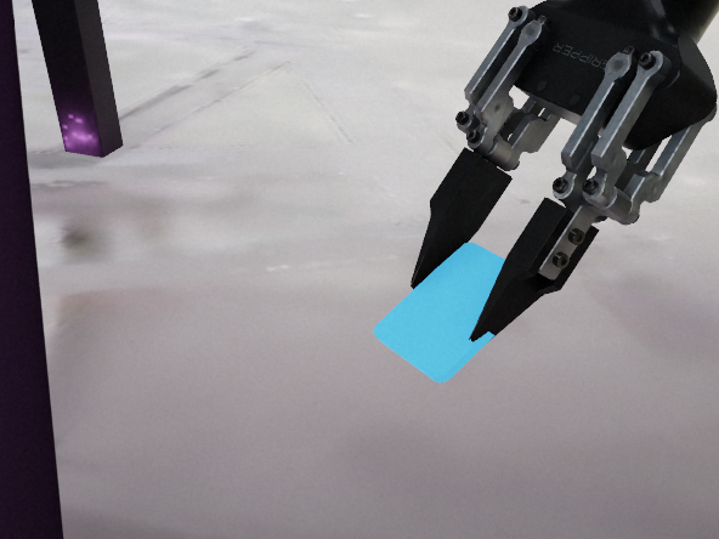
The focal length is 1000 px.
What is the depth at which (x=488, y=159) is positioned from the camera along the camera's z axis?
401 mm

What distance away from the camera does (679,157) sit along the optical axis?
352 millimetres

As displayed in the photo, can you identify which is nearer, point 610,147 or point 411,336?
point 610,147

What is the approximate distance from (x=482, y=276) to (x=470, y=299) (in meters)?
0.011

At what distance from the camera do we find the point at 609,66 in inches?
13.60

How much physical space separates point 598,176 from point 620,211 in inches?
0.59

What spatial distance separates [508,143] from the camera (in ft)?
1.323

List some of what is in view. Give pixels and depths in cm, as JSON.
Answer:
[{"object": "blue rectangular block", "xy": [429, 339], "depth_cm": 38.2}]

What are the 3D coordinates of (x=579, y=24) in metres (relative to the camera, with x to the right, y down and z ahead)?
(0.083, -0.092, 0.375)

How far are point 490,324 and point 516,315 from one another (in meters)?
0.011

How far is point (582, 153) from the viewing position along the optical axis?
346mm

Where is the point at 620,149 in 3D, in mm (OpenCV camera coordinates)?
(88, -41, 336)

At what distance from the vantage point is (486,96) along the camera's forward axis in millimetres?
389

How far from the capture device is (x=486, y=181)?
39.9cm

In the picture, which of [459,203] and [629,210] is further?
[459,203]

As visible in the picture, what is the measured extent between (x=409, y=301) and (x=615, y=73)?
0.397ft

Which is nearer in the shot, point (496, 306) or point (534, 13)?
point (496, 306)

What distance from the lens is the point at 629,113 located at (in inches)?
13.08
